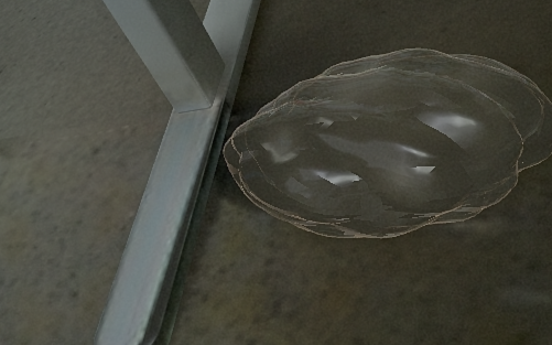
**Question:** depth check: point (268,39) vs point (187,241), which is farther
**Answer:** point (268,39)

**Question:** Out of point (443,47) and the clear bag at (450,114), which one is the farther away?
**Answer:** point (443,47)

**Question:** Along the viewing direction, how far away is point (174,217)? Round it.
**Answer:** 0.73 meters

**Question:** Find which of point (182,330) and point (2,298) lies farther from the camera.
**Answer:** point (2,298)

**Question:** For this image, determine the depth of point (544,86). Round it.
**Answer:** 0.71 meters

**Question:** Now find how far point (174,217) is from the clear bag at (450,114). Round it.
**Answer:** 0.30 meters

